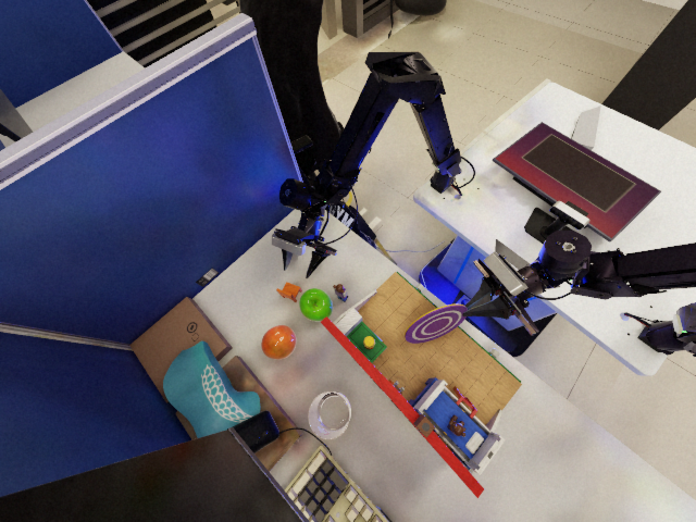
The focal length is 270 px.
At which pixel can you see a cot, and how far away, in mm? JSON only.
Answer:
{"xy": [486, 447], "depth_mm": 419}

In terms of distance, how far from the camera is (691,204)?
73.9 centimetres

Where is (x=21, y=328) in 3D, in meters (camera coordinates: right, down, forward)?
(-0.537, 0.112, 0.447)

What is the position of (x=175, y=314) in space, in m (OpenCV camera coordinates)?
(-0.426, 0.133, 0.672)

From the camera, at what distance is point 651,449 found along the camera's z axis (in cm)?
111.0

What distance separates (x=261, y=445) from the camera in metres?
0.514

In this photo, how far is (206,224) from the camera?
0.606 meters

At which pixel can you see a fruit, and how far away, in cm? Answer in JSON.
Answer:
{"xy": [281, 344], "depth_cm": 58.2}

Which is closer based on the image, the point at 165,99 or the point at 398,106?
the point at 165,99

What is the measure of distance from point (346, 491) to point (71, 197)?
0.667 meters

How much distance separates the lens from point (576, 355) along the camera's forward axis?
127.3 cm

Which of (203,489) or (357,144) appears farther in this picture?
(357,144)

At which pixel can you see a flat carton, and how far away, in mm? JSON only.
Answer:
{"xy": [169, 332], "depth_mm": 655}

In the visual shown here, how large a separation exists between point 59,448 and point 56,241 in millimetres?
288

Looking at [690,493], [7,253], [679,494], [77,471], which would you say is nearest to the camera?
[77,471]

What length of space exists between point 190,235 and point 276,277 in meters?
0.228

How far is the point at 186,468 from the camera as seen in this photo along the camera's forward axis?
11.70 inches

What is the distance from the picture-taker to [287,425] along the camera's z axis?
21.97 inches

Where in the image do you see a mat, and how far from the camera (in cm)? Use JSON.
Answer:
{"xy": [434, 322], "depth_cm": 51.6}

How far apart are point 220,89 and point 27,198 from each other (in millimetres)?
309

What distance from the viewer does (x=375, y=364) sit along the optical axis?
0.573 meters
